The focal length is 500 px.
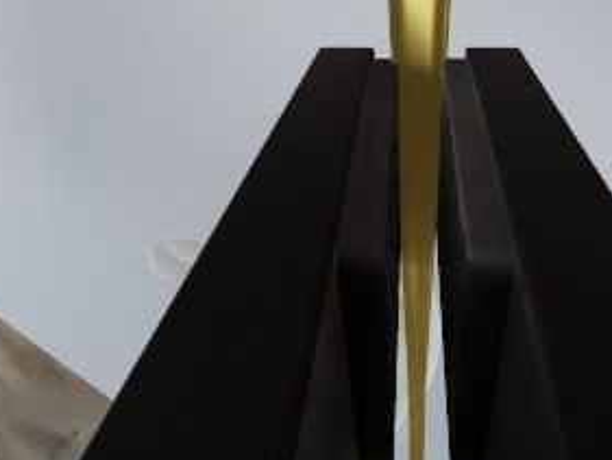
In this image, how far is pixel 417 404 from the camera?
0.09 metres

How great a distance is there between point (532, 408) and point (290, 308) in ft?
0.05

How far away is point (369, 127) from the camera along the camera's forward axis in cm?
4.4

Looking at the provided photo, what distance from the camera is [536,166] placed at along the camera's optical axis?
0.04 meters

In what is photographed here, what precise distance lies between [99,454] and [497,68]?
1.87 inches

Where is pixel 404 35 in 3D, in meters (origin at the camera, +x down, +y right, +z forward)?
(-0.022, 0.011, 0.054)

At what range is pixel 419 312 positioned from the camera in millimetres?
78

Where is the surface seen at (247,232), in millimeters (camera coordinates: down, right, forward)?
(0, -3, 33)

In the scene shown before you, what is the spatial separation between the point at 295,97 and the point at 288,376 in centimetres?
3.1

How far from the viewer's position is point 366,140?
0.04 m

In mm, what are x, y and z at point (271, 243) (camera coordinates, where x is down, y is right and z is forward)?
(1, -2, 32)

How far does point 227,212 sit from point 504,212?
0.02 m

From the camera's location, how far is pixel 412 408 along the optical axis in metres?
0.09

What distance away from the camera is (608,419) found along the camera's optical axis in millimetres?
20

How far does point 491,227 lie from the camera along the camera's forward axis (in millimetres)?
32

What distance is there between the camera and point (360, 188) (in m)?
0.04

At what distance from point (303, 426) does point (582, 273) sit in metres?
0.02
